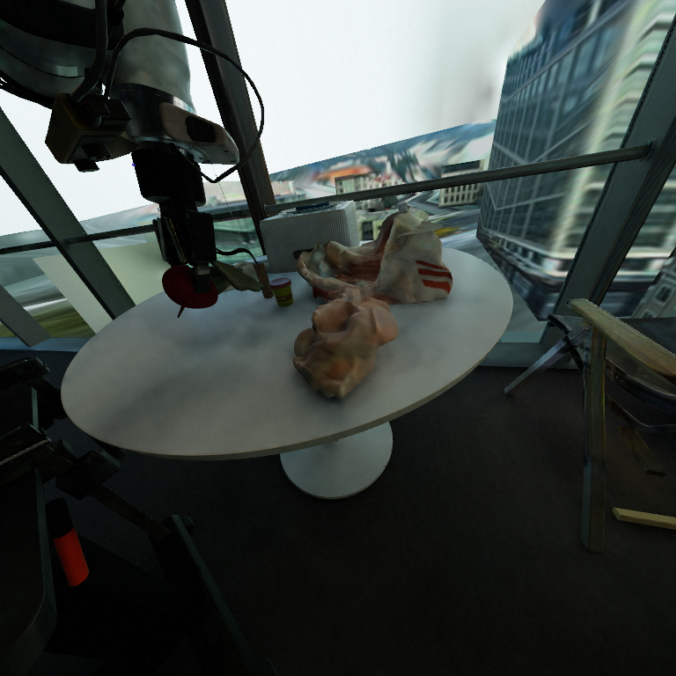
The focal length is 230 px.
Input: What distance separates the surface at (x=311, y=439) from the camera in centimetres? A rough figure will do.
Output: 24 centimeters
Input: Who's farther from the camera here, the folding chair at pixel (x=642, y=370) or the surface at (x=570, y=642)?
Output: the folding chair at pixel (x=642, y=370)
Input: I wonder if the crumpled bag at pixel (x=334, y=356) is further away from the camera than the metal cylinder at pixel (x=261, y=271).
Output: no
